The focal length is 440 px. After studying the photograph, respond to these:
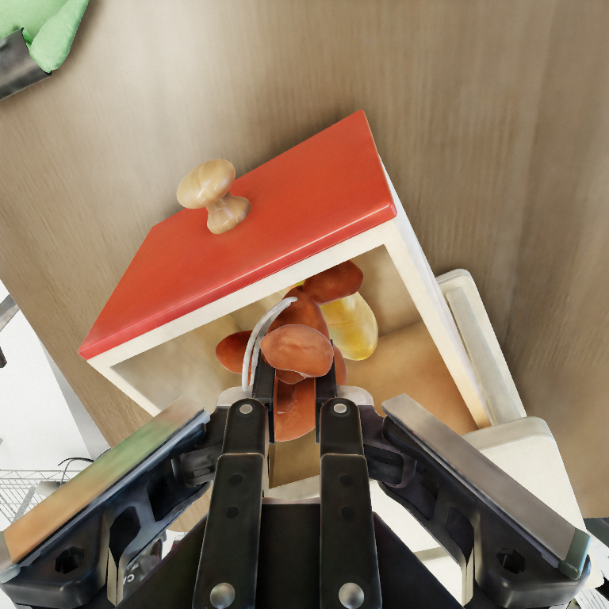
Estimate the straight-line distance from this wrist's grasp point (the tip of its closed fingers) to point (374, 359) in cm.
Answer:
7.5

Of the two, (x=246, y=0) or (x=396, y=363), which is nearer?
(x=246, y=0)

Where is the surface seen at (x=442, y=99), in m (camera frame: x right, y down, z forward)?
(0.059, -0.088, 0.188)

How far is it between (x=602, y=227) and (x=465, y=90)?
10.6 cm

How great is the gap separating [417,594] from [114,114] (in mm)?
207

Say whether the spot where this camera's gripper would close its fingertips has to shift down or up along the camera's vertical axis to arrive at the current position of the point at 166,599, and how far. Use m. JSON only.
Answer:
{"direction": "down", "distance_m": 0.039}

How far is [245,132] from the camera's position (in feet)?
0.649

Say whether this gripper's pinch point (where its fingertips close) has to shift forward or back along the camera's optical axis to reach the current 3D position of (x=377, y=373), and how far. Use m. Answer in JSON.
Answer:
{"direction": "forward", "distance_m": 0.053}

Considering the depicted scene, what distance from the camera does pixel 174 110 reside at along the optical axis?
0.632 ft

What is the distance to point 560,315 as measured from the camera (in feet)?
0.857

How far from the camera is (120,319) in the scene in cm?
14.9

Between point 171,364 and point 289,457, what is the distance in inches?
3.23

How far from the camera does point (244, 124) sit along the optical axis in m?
0.196

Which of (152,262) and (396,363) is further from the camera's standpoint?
(396,363)

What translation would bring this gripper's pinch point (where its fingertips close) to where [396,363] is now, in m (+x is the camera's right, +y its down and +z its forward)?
(0.052, 0.009, 0.052)

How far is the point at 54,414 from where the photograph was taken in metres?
1.495

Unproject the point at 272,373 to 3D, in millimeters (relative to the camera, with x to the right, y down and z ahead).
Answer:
(-11, 24, 156)

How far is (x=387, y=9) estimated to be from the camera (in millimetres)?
168

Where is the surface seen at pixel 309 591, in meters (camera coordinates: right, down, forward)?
(0.001, 0.060, 0.091)

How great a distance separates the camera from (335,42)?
176 mm

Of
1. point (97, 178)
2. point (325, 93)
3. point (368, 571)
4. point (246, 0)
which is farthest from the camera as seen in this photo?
point (97, 178)

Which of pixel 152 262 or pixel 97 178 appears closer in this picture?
pixel 152 262

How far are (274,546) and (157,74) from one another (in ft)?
0.595

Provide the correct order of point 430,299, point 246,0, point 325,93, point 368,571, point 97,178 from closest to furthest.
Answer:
1. point 368,571
2. point 430,299
3. point 246,0
4. point 325,93
5. point 97,178

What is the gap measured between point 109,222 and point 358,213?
0.527 feet

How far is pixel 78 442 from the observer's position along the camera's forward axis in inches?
62.70

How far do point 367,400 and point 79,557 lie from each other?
9.0 centimetres
